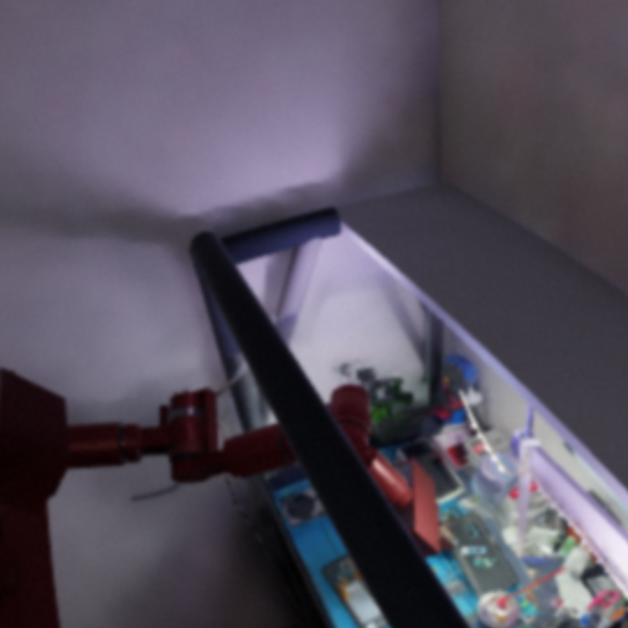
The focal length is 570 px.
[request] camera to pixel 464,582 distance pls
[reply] Relative to the camera, pixel 464,582 sits at a depth of 85.8 centimetres.
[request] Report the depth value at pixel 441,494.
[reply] The depth of pixel 441,494 is 98.4 centimetres.
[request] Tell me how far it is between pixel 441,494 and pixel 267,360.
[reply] A string stretched from pixel 441,494 to pixel 267,360 would measure 56.7 centimetres.
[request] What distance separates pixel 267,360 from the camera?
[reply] The distance between the lens and pixel 267,360 is 57.7 centimetres.
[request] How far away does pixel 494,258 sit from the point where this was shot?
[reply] The estimated depth of pixel 494,258 from the camera is 77.6 centimetres.
